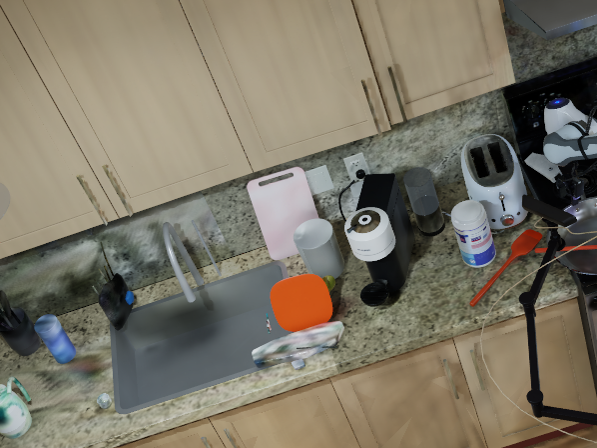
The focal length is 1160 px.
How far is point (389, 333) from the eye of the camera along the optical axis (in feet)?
11.848

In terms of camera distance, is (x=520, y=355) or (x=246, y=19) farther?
(x=520, y=355)

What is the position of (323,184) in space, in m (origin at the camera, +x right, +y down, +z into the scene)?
(0.085, -0.132, 3.872)

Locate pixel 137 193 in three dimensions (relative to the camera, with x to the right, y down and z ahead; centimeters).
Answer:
(-47.3, -8.9, 340.1)

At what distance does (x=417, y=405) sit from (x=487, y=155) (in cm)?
85.1

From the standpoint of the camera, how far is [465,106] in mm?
3759

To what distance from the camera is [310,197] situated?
12.667 feet

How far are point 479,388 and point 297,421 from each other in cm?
60.7

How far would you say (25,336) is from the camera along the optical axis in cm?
392.5

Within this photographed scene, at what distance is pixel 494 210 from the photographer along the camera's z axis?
3.686 meters

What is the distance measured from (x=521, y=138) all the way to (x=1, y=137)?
165.6 centimetres

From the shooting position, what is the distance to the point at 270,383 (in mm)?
3612

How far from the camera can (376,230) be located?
11.472 feet

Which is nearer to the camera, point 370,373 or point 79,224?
point 79,224

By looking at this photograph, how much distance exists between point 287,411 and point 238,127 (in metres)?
1.001

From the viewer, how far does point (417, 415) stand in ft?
12.771

